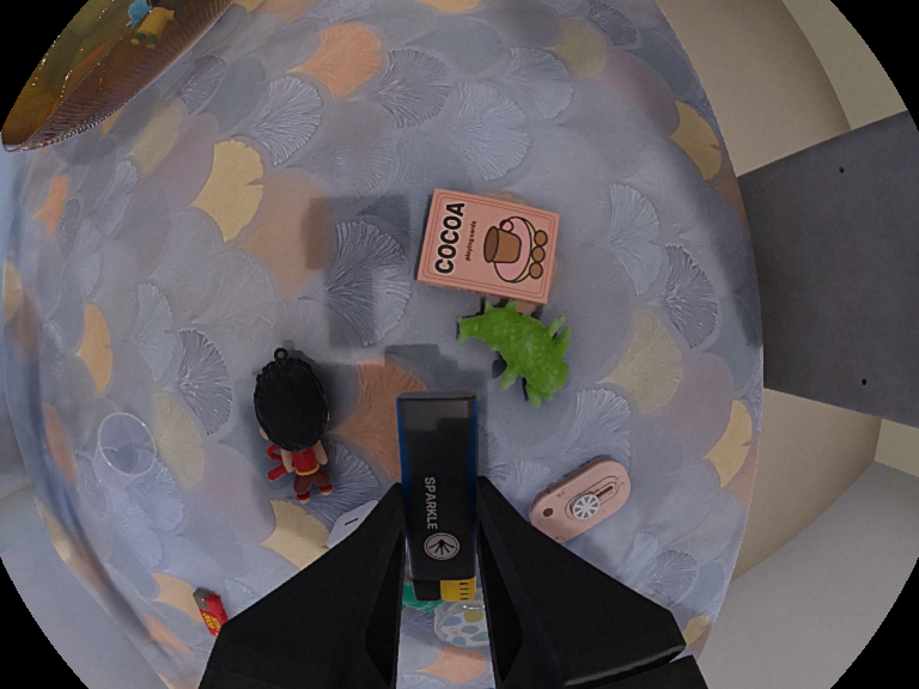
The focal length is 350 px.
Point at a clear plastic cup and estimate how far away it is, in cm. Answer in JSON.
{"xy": [113, 471], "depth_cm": 11.4}
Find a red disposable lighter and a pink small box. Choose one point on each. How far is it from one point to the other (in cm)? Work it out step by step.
Red disposable lighter: pixel (218, 614), depth ≈ 15.0 cm
Pink small box: pixel (474, 238), depth ≈ 13.7 cm
Offset across the image ≈ 29.0 cm
Depth offset = 15.0 − 13.7 = 1.3 cm
Distance = √(offset across the image² + depth offset²) = √(29.0² + 1.3²) = 29.0 cm
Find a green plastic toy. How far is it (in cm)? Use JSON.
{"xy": [525, 357], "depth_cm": 13.6}
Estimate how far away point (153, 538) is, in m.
0.15
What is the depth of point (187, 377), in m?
0.15
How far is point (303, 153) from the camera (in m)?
0.14
